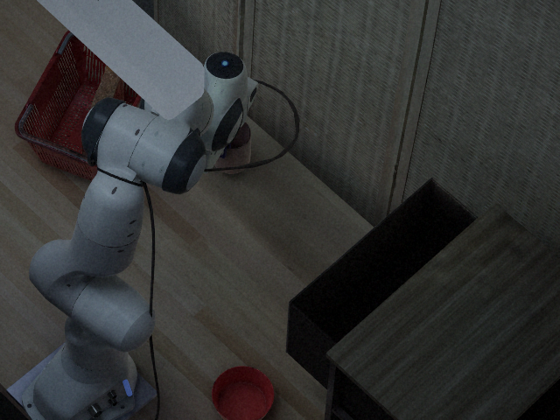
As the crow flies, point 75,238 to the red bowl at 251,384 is 0.60 m.
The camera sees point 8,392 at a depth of 4.12 m.
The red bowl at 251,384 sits 4.15 m from the camera.
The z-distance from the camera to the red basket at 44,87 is 4.33 m.
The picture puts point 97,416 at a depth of 4.05 m.
